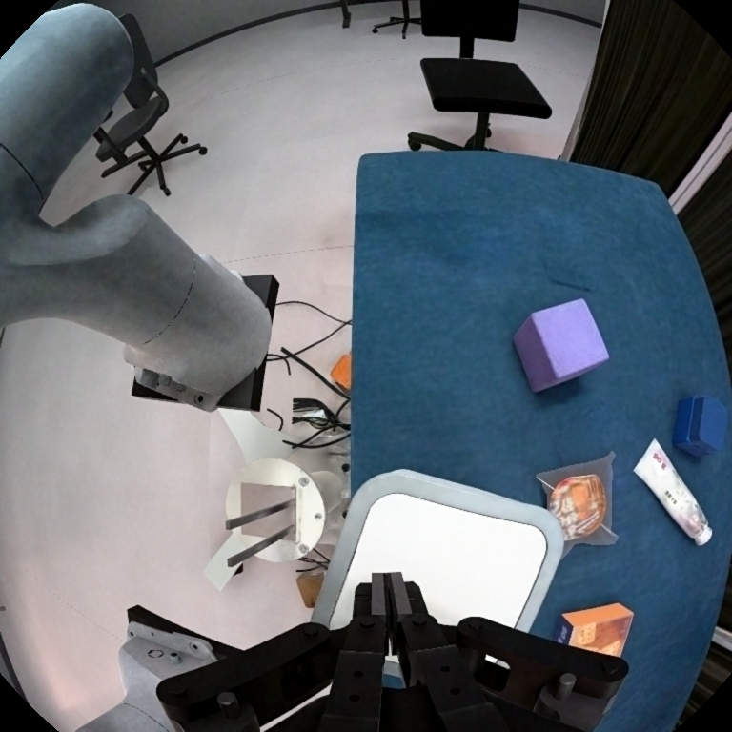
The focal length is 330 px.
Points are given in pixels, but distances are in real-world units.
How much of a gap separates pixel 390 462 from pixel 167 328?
0.26 metres

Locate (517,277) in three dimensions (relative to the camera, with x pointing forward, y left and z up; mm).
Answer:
(377, -191, 112)

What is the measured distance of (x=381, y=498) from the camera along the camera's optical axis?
0.18 meters

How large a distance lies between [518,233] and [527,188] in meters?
0.10

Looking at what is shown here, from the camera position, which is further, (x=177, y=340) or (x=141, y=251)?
(x=177, y=340)

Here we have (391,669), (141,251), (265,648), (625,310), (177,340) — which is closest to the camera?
(265,648)

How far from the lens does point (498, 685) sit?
64 millimetres

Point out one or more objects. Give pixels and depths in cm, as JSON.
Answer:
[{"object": "blue block", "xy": [692, 422], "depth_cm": 26.1}, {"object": "white toothpaste tube", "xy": [654, 472], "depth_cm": 28.1}, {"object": "purple cube block", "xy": [555, 341], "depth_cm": 27.9}, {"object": "wrapped pastry", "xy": [584, 487], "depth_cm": 28.0}]

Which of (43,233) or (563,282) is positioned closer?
(43,233)

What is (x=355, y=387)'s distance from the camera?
36.8 centimetres

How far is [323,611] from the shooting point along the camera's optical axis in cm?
16.4

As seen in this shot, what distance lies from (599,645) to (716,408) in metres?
0.32

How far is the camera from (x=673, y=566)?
0.798ft

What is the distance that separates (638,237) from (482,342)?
0.35m

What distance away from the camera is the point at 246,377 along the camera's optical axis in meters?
0.36

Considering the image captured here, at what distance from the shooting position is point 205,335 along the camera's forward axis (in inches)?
11.13

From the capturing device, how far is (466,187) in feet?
1.39

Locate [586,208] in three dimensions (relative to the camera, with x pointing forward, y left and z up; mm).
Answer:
(392, -345, 246)
